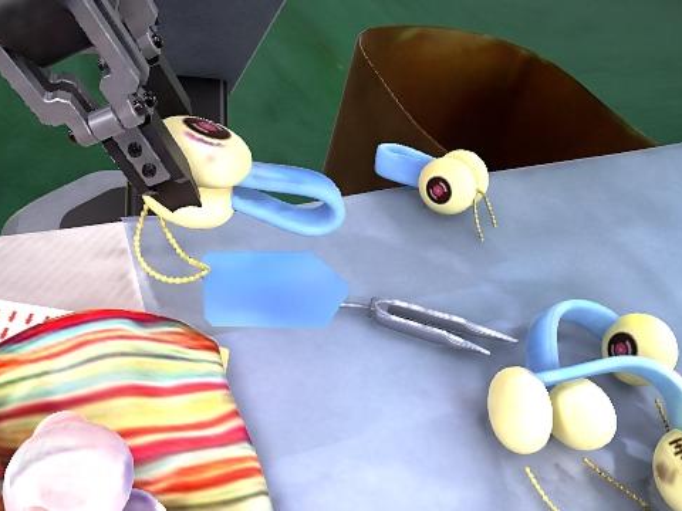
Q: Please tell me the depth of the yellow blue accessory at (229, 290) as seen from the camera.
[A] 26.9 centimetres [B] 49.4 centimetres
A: [A]
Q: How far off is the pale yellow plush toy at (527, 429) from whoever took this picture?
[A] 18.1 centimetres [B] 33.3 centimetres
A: [B]
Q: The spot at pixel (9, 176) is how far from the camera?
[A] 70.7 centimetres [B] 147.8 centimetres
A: [B]
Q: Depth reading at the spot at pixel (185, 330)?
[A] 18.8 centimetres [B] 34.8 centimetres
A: [B]
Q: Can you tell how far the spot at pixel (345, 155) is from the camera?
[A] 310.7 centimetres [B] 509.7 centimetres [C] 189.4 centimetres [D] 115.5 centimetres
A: [D]
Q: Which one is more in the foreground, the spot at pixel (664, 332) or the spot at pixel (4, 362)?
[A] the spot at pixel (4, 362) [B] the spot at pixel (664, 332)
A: [A]
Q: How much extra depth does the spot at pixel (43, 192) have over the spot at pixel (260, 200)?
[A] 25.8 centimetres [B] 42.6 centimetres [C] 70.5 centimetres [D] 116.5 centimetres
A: [D]
